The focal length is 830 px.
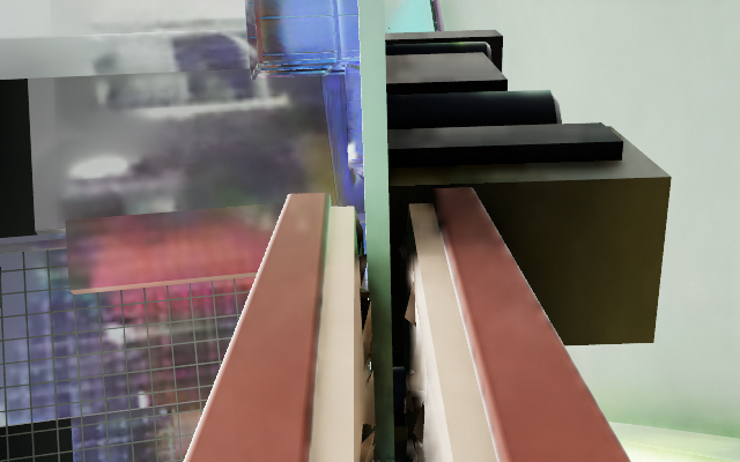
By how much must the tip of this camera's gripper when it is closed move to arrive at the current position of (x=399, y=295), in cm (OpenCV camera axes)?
(0.2, -0.1, 1.1)

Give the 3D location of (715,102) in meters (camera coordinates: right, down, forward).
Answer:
(0.139, -0.052, 0.333)

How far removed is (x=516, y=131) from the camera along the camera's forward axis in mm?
89

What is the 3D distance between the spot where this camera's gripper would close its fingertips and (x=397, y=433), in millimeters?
43

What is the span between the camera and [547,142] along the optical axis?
8.4 centimetres

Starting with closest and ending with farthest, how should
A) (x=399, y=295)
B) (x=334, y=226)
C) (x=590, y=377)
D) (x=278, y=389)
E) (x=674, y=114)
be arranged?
(x=278, y=389) → (x=334, y=226) → (x=399, y=295) → (x=674, y=114) → (x=590, y=377)

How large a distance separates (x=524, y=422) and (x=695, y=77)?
340mm

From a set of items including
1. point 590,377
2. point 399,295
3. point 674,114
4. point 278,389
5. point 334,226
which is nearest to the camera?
point 278,389

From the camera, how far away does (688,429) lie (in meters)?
0.37

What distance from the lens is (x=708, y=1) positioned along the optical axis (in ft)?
1.09

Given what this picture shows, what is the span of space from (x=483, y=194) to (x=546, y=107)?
0.03 m

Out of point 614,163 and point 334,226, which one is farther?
point 614,163

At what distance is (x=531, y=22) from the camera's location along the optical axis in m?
0.49

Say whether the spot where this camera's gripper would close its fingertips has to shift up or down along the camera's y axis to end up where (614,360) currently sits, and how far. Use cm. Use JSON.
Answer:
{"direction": "down", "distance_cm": 6.0}

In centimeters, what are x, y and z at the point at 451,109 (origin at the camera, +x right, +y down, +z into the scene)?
(1.0, -1.5, 10.3)

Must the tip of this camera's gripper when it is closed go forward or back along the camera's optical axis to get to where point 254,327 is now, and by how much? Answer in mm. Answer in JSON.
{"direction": "back", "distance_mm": 25}

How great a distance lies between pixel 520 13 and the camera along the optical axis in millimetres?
509

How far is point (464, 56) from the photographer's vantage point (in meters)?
0.14

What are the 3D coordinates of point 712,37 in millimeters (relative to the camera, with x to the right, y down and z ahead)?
(137, -78, 331)

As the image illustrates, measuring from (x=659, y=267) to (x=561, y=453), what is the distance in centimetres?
5.1

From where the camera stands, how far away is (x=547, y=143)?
0.08 m

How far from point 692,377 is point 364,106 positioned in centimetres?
35.1

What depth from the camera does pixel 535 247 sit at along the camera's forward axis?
0.267 ft

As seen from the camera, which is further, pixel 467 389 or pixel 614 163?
pixel 614 163

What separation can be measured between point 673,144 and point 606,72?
2.66 inches
